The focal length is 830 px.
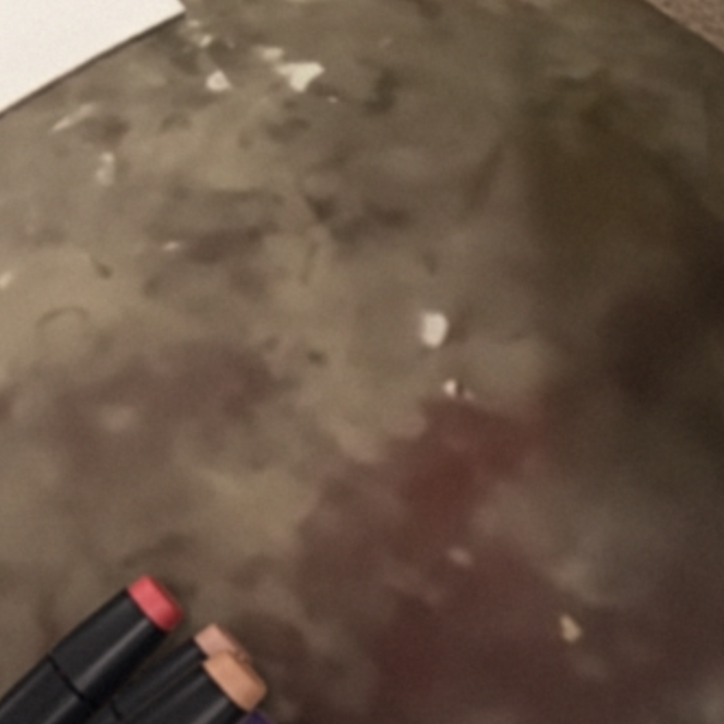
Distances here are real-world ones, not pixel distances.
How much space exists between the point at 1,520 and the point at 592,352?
147mm

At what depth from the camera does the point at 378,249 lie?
0.208 meters

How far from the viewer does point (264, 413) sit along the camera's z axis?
0.627 ft

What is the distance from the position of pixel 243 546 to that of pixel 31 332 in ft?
0.274

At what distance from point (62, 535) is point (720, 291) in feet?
0.559

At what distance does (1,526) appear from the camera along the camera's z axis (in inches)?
7.29

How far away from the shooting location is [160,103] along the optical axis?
23.8cm

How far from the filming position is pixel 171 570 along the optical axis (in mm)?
177

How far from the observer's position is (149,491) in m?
0.185

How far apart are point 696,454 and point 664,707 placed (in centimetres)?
5.7

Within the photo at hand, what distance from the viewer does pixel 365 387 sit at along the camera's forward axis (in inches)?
7.55

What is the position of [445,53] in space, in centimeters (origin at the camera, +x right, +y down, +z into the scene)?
(2.5, -9.2, 23.7)

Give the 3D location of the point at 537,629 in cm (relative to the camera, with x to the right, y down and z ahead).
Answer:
(3.7, 5.5, 16.5)

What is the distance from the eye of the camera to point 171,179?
0.736 feet

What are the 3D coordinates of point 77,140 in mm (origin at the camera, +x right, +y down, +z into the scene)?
(-84, -68, 236)

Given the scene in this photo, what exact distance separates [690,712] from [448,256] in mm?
120

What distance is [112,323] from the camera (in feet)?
0.676

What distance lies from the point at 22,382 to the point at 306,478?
0.079 metres
